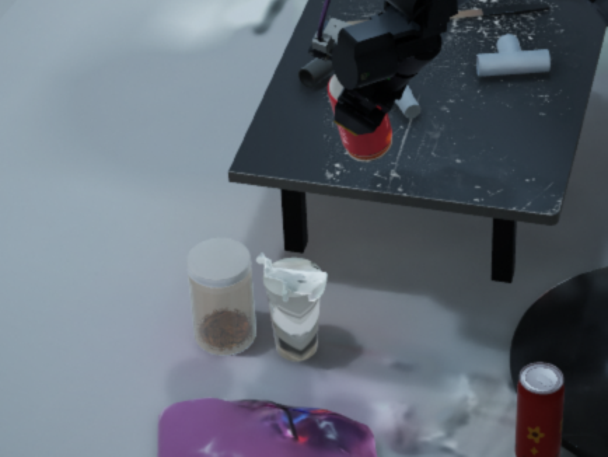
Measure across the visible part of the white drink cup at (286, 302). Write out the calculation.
Physical span ≈ 14.1 cm
Edges: (279, 354), (293, 257)
Span in pixels = √((293 − 279)² + (354 − 257)²) = 98 px
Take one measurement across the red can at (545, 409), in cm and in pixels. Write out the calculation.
Physical span ≈ 5.6 cm
Edges: (517, 408), (563, 410)
Span in pixels = √((563 − 517)² + (410 − 408)²) = 46 px
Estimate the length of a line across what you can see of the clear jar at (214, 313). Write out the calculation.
Physical span ≈ 8.8 cm
Edges: (192, 316), (254, 310)
Span in pixels = √((254 − 192)² + (316 − 310)²) = 62 px
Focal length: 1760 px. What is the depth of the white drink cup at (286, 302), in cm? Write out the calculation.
Distance from the camera = focal length × physical span / span in pixels = 1760 × 14.1 / 98 = 253.2 cm
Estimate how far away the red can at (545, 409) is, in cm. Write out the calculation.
Distance from the camera = focal length × physical span / span in pixels = 1760 × 5.6 / 46 = 214.3 cm
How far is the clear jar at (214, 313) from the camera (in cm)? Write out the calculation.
Distance from the camera = focal length × physical span / span in pixels = 1760 × 8.8 / 62 = 249.8 cm
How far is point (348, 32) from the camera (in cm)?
208.6
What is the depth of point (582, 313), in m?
2.437
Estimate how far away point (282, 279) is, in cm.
239.6
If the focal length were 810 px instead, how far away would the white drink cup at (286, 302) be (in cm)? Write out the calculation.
Distance from the camera = focal length × physical span / span in pixels = 810 × 14.1 / 98 = 116.5 cm
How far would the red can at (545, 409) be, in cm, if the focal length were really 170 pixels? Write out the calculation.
Distance from the camera = focal length × physical span / span in pixels = 170 × 5.6 / 46 = 20.7 cm
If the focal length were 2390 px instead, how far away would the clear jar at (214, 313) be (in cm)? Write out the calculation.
Distance from the camera = focal length × physical span / span in pixels = 2390 × 8.8 / 62 = 339.2 cm
